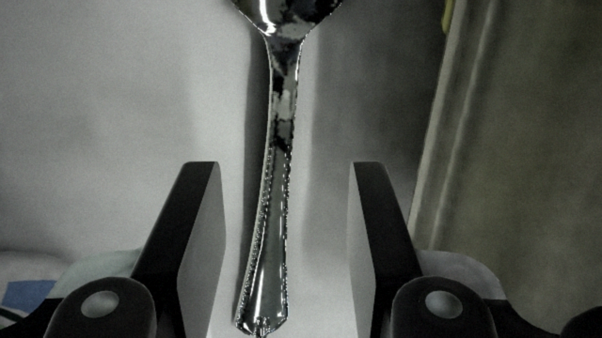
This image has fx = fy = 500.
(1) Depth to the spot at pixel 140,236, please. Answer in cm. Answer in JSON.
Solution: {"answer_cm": 15.9}
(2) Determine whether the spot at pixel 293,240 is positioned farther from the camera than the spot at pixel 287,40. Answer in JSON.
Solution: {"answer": true}
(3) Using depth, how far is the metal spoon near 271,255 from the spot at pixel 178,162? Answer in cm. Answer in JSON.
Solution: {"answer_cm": 4.6}
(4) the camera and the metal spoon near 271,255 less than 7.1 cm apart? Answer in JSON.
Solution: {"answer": false}
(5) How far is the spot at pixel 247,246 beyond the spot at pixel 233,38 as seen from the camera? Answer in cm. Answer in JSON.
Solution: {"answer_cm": 3.8}
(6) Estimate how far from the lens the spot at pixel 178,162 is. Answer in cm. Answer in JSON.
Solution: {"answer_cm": 14.9}
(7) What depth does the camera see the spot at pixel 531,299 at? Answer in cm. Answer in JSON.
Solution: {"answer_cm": 12.4}
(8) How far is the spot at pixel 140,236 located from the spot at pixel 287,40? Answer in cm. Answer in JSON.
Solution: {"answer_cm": 7.8}
